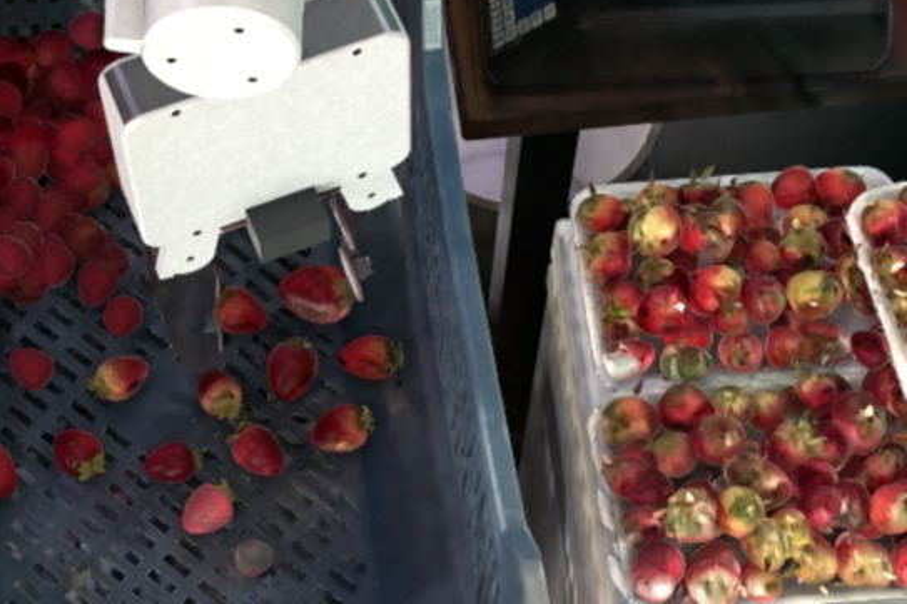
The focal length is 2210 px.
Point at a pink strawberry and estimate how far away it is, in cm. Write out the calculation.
Position in the image: (204, 516)
Opposite edges: (183, 526), (231, 490)
Span in the image = √((231 − 183)² + (526 − 490)²) = 60 px
True span ≈ 3.8 cm
Distance from the camera = focal length × true span / span in the image = 2210 × 3.8 / 60 = 140.0 cm
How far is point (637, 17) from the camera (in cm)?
165.7
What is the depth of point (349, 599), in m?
1.394
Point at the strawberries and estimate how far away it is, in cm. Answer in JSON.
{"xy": [782, 509], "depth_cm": 132.1}
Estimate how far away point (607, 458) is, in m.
1.331
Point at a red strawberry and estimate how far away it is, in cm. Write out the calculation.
Position in the image: (254, 456)
Opposite edges: (237, 429), (280, 472)
Span in the image = √((280 − 237)² + (472 − 429)²) = 61 px
True span ≈ 3.9 cm
Distance from the camera = focal length × true span / span in the image = 2210 × 3.9 / 61 = 141.3 cm
